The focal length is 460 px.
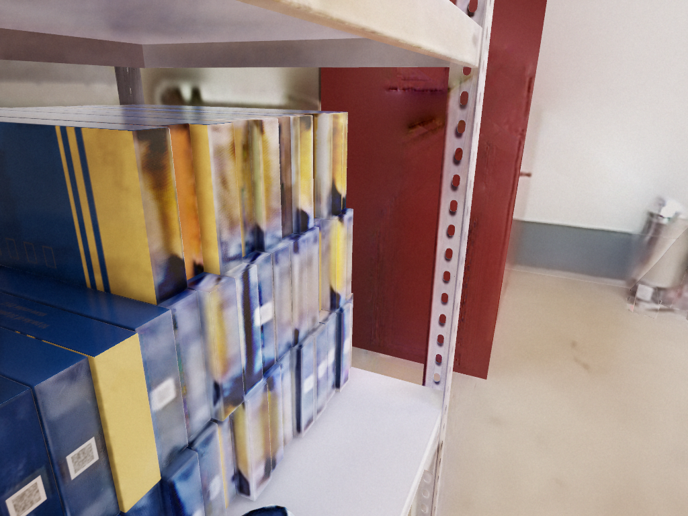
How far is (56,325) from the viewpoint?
0.805ft

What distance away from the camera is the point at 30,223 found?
296mm

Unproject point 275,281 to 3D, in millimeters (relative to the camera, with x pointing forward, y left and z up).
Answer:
(371, 55, -19)

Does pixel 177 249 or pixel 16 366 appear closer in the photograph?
pixel 16 366

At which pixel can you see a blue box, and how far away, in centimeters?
[87,459], 22.7 centimeters

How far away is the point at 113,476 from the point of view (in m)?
0.245

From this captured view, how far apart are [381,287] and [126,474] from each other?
0.907 m

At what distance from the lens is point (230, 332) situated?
31.5 cm

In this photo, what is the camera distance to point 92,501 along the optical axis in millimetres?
234

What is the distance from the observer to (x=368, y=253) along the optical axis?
1.115 meters

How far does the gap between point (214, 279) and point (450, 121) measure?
0.263 m

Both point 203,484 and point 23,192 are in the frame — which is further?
point 203,484

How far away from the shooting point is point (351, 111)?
1021mm

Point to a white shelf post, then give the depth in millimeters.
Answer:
(454,106), 421 millimeters

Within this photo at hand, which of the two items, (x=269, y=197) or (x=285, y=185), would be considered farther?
(x=285, y=185)

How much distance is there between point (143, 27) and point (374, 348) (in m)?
0.947

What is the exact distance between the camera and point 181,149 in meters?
0.282

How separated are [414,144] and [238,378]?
76.9cm

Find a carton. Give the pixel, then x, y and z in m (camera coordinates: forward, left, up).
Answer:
(228, 373), at (0.319, 0.081, -0.081)

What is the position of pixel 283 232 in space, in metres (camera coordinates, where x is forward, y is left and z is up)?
(0.394, 0.052, 0.022)
